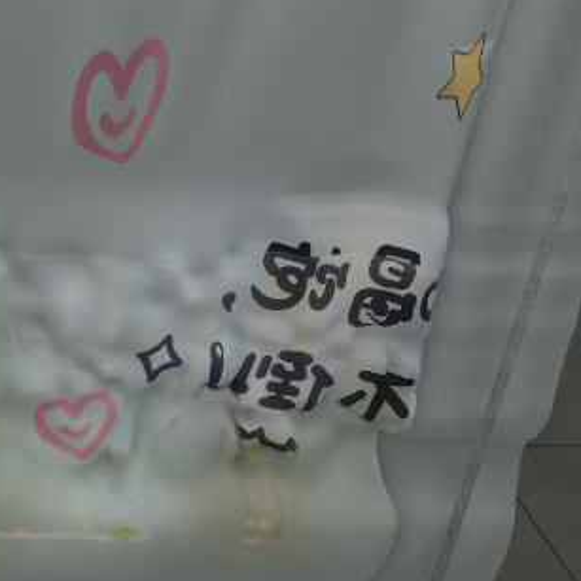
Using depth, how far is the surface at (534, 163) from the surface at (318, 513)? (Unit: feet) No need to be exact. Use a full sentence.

The distance separating the surface at (534, 163) and the surface at (318, 513) is roughly 2ft.

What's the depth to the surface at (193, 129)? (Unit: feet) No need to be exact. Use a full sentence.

The distance between the lens and the surface at (193, 129) is 13ft.

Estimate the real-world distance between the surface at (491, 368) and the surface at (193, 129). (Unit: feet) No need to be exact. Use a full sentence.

From the surface at (491, 368) to the surface at (193, 129) it is 2ft.

